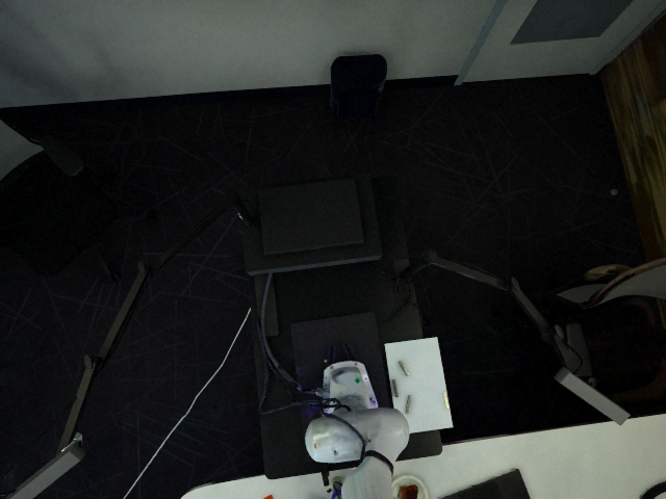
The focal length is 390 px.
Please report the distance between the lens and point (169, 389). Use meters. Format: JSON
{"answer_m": 2.20}
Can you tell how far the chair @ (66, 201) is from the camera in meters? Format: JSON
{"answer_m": 1.91}
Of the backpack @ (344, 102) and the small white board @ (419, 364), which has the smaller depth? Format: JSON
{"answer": "small white board"}
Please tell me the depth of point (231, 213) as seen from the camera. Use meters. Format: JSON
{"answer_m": 2.41}
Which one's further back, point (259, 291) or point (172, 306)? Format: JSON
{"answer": "point (172, 306)"}
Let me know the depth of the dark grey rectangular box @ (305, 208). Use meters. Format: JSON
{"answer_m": 1.39}
